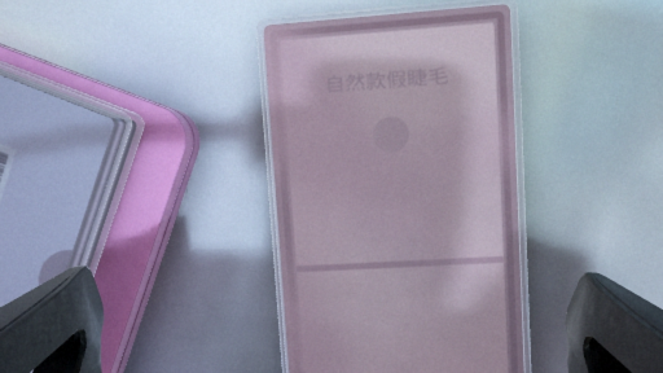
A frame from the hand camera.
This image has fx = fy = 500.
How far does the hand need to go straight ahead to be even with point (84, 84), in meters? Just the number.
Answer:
0.069
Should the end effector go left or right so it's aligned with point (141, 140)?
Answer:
left
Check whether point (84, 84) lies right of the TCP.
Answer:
no
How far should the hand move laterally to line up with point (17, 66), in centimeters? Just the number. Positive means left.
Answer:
+9.3
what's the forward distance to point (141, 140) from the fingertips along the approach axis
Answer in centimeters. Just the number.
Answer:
5.9
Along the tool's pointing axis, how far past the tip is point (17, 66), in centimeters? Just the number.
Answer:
7.3
